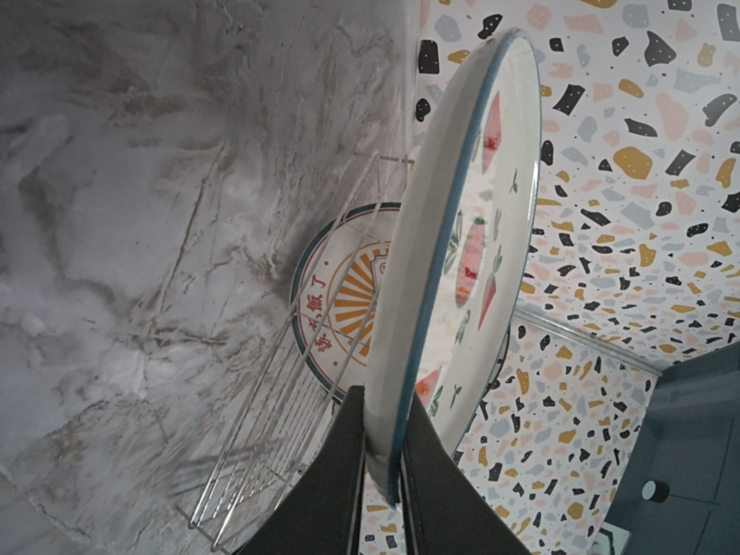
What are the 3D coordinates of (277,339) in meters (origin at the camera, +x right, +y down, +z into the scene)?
(-0.067, 0.045, 0.248)

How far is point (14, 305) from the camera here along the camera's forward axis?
0.252ft

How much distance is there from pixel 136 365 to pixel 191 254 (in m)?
0.066

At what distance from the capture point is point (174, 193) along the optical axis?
14.0cm

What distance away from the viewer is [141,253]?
0.134m

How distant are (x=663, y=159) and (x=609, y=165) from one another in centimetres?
8.6

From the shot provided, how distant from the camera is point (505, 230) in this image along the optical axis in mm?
210

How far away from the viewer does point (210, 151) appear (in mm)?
151

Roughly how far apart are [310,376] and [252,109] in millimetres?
402

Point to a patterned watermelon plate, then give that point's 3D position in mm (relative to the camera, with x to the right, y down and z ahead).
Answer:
[470,186], at (36, -32, 120)

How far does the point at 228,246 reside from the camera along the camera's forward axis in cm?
19.7

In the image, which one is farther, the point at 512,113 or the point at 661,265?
the point at 661,265

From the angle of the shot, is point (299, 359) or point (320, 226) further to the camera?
point (299, 359)

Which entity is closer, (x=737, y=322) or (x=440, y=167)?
(x=440, y=167)

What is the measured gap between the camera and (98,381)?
126 mm

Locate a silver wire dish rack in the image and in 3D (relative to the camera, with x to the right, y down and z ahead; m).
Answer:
(274,505), at (-0.064, 0.153, 0.197)

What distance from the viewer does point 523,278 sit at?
32.22 inches

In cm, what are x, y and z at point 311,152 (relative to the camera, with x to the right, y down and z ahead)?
(-4.3, -9.1, 24.7)

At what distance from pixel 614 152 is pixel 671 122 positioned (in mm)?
103
